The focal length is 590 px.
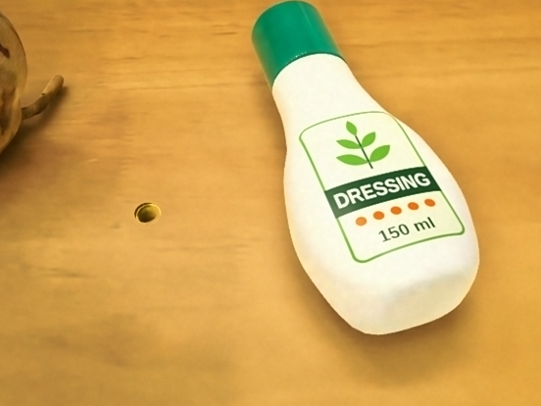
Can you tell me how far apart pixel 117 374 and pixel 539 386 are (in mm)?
147

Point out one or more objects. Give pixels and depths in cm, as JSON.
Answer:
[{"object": "white dressing bottle", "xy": [352, 191], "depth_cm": 19.9}]

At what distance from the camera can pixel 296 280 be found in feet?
0.750

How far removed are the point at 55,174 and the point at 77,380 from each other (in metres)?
0.093

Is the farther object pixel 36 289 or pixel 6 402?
pixel 36 289

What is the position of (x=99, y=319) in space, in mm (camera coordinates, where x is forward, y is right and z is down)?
(222, -64, 43)

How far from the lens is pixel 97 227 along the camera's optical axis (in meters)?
0.243

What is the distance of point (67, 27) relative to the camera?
308 millimetres

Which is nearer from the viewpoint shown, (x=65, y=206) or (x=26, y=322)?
(x=26, y=322)

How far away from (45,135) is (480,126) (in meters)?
0.198

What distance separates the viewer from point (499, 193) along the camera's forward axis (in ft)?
0.813

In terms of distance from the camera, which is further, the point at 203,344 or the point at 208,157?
the point at 208,157

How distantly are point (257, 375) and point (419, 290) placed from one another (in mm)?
66

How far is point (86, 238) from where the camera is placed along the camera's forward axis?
240 millimetres

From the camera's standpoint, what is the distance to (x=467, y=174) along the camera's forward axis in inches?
9.98

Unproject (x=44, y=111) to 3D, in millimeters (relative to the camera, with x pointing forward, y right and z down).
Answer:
(277, -106, -43)

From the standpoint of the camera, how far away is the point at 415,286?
183 millimetres

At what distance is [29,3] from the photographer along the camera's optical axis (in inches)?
12.57
